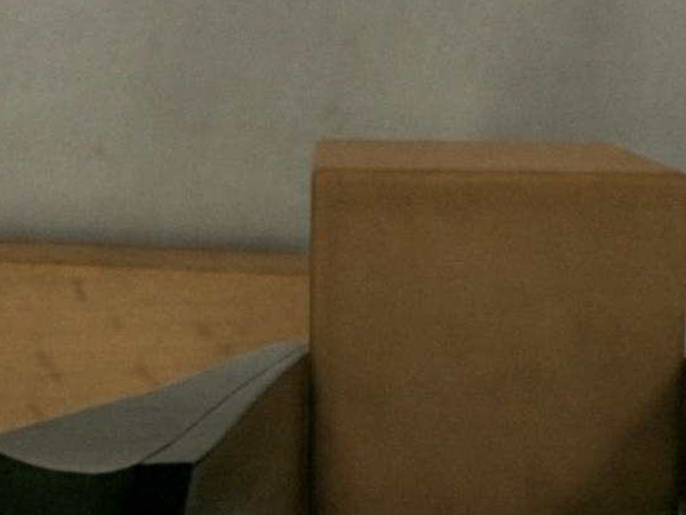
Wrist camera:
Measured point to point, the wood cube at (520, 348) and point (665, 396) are 1.2 centimetres apart.
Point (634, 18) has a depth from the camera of 18.7 centimetres.
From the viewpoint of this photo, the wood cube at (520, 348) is 11.2 centimetres away.
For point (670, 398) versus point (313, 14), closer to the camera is point (670, 398).
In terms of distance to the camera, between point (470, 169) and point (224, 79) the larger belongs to point (224, 79).
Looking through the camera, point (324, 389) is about 11.3 centimetres away.
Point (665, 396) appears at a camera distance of 11.3 centimetres.
